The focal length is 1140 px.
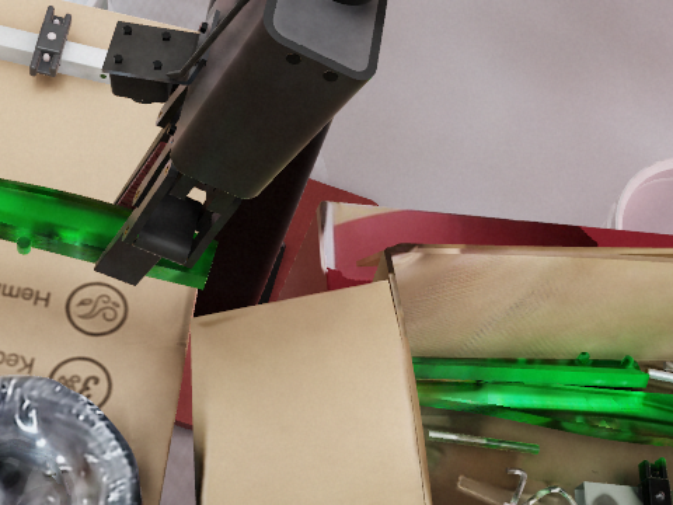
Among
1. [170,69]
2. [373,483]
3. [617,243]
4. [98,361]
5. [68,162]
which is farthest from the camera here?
[617,243]

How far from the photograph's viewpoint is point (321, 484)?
0.577 m

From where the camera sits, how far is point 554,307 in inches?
28.09

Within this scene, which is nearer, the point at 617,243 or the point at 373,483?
the point at 373,483

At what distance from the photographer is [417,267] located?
650 mm

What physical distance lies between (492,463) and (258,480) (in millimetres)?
212

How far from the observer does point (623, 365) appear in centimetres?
79.0

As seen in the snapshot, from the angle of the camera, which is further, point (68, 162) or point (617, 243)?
point (617, 243)

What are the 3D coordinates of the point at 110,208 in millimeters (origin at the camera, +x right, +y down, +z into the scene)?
(-116, -23, 587)

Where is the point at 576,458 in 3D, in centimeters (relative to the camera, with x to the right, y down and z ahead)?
(16.0, 13.7, 75.9)

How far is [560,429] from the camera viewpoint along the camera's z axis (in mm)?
764

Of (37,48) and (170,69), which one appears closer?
(170,69)

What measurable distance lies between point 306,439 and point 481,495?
0.614ft

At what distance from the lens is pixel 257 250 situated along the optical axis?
149.0 centimetres

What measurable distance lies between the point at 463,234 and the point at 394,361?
24.3 cm

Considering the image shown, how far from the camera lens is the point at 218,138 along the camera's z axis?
0.430 meters

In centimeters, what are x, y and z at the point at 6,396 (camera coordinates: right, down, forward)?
(-16.9, 7.4, 58.7)

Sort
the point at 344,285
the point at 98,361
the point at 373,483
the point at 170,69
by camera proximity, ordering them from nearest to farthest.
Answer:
the point at 170,69, the point at 373,483, the point at 98,361, the point at 344,285

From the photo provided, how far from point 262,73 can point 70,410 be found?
0.872 ft

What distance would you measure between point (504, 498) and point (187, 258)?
0.324m

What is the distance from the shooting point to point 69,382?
2.154ft

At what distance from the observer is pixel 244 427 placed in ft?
1.967

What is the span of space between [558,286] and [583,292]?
0.020 m
